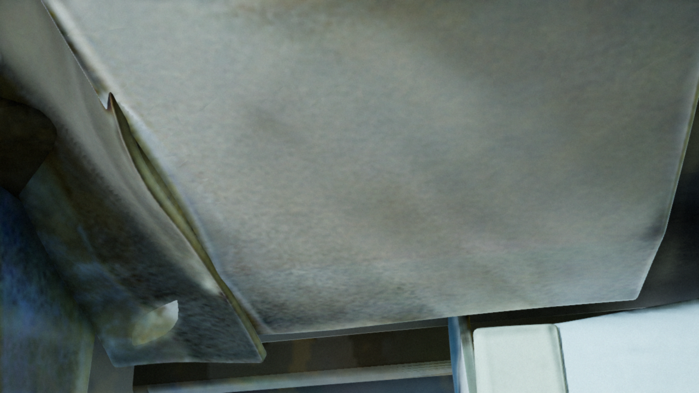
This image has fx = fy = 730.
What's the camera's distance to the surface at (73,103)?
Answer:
The surface at (73,103) sits about 10.5 cm away.
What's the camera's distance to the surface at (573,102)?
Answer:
The surface at (573,102) sits about 9.3 cm away.
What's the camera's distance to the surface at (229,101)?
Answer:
The surface at (229,101) sits about 9.4 cm away.
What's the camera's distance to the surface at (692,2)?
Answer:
The surface at (692,2) sits about 8.2 cm away.
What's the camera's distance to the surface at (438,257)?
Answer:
The surface at (438,257) sits about 12.0 cm away.
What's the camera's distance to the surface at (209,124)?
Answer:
The surface at (209,124) sits about 9.7 cm away.
